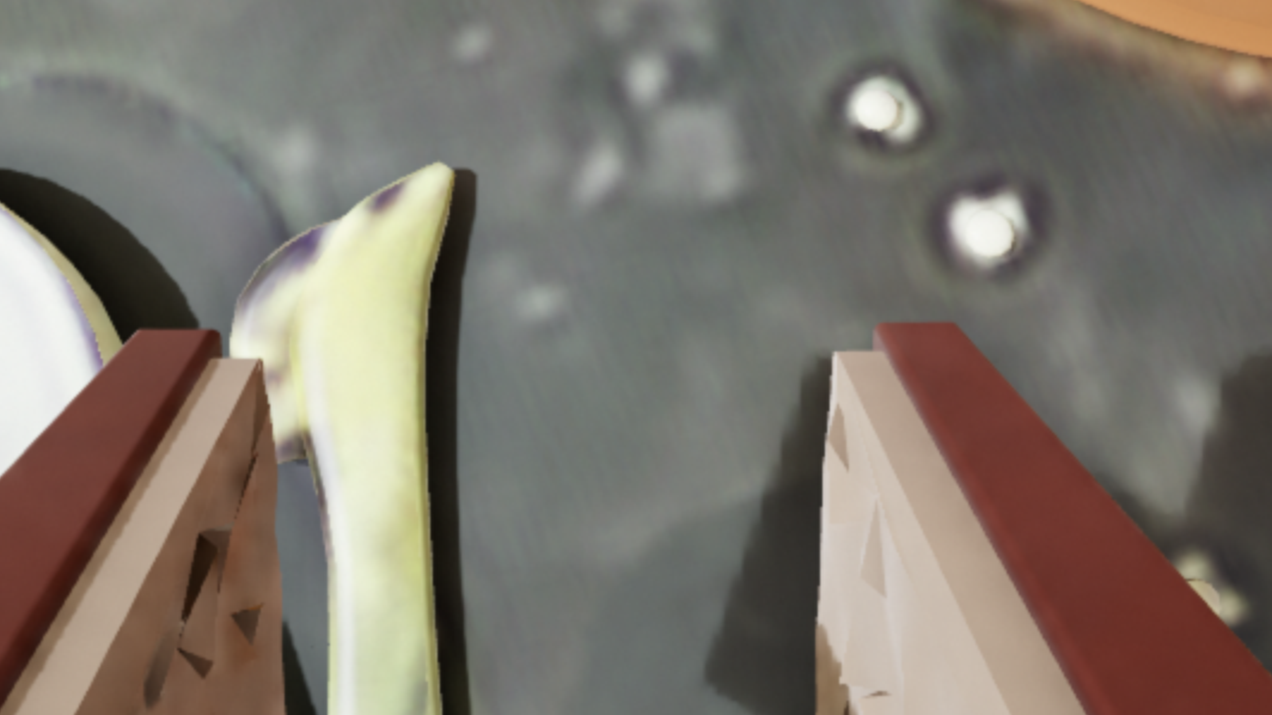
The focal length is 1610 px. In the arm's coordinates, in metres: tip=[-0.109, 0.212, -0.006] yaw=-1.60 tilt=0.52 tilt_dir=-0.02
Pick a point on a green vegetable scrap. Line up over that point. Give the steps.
Green vegetable scrap: at (359, 355)
Spot straight below the gripper: (559, 604)
Gap right in the image ≈ -0.013 m
Gap up in the image ≈ 0.017 m
Image right, in the arm's axes = (cos(yaw), sin(yaw)) = (cos(-1.60), sin(-1.60)) = (-0.029, -1.000)
Image up, in the arm's axes = (-sin(yaw), cos(yaw)) = (1.000, -0.029)
Move = gap right × image right + gap up × image up = -0.013 × (-0.029, -1.000) + 0.017 × (1.000, -0.029) = (0.017, 0.013) m
Goal = tip + move = (-0.109, 0.212) + (0.017, 0.013) = (-0.092, 0.225) m
Distance to move = √(0.017² + 0.013²) = 0.021 m
Lined up to begin with (within 0.02 m)? 0.021 ≥ 0.02, so no
